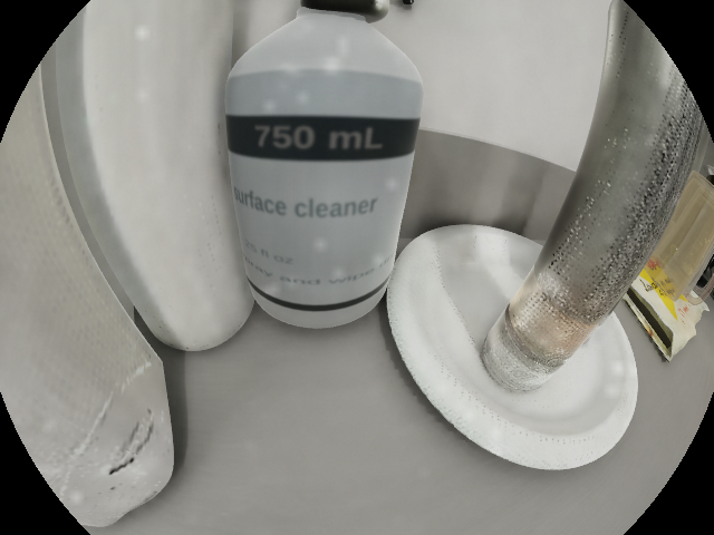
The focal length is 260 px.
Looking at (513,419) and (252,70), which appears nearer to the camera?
(252,70)

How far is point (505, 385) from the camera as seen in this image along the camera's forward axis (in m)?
0.12

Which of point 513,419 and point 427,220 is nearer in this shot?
point 513,419

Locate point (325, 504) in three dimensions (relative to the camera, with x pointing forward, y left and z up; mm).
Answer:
(76, 13, -99)

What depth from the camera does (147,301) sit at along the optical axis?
3.80 inches

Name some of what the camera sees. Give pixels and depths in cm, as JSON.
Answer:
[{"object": "grinder", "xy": [534, 343], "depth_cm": 10.1}, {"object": "surface cleaner bottle", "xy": [295, 90], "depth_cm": 6.8}, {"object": "paper towel roll", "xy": [157, 161], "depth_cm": 6.5}]

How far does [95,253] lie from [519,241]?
0.34m

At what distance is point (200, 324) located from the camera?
11.5cm

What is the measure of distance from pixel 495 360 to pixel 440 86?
0.20 m

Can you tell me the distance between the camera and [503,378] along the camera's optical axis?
12.0cm

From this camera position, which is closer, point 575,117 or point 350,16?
point 350,16

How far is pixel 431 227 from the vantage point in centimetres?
23.4

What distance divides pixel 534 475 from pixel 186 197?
0.677ft

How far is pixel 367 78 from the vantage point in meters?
0.07

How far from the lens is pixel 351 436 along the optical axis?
10.3 cm

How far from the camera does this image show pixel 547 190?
22.6 centimetres

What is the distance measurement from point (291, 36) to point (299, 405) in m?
0.16

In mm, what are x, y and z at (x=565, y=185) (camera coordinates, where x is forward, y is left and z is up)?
(225, -242, 95)
